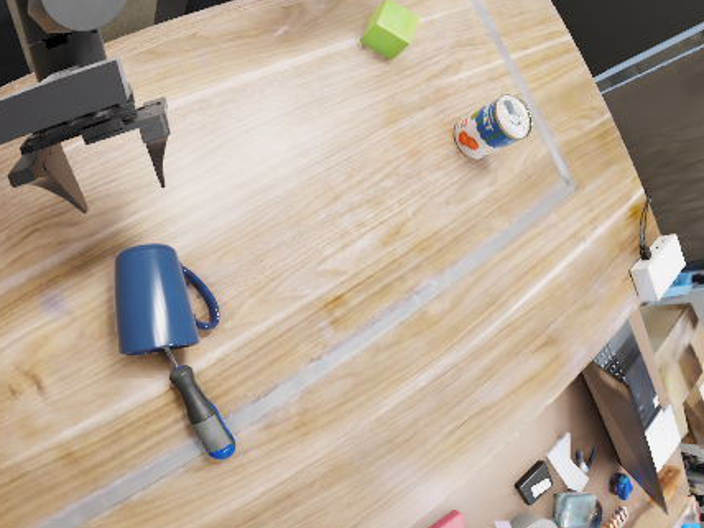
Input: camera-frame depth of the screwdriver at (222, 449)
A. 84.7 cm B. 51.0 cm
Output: B. 51.0 cm
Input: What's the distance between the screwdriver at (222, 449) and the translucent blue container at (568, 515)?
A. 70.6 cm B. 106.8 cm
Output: A. 70.6 cm
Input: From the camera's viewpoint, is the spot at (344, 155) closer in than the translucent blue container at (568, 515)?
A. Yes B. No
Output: A. Yes
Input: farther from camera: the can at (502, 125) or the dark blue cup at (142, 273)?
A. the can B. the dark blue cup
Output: A. the can
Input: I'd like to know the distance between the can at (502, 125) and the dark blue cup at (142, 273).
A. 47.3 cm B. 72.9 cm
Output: A. 47.3 cm
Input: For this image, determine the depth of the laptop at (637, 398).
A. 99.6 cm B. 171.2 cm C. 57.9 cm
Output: A. 99.6 cm
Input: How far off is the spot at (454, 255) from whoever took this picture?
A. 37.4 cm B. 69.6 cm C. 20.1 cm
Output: B. 69.6 cm
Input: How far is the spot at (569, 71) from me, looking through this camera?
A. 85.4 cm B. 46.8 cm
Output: A. 85.4 cm
